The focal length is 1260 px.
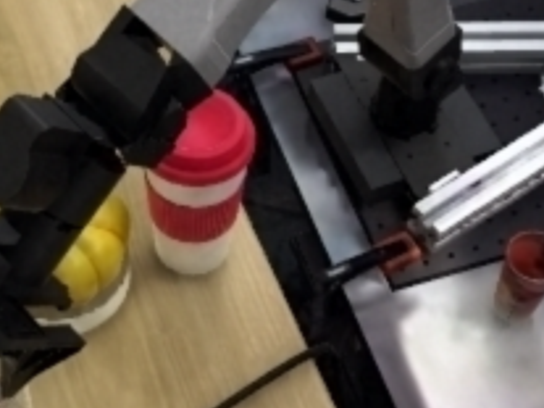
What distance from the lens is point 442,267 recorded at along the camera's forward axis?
1.193 meters

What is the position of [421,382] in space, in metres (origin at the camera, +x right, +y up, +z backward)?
(0.134, -0.161, -1.139)

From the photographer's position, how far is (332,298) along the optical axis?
120.9 cm

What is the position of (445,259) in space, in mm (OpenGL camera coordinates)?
(162, -52, -1197)

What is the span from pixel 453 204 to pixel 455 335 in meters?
0.124

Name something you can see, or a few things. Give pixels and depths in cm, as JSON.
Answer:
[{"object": "red cup", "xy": [526, 264], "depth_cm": 116.3}]

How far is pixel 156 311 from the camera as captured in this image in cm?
111.0

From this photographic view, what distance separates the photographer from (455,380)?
44.99 inches

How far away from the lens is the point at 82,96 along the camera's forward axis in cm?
85.3

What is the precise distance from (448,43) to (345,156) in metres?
0.171

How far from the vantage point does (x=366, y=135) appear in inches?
48.44

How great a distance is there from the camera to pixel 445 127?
1240 millimetres

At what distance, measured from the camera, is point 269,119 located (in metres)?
1.291

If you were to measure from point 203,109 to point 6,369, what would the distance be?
272 mm

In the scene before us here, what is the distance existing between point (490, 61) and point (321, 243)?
0.887 feet
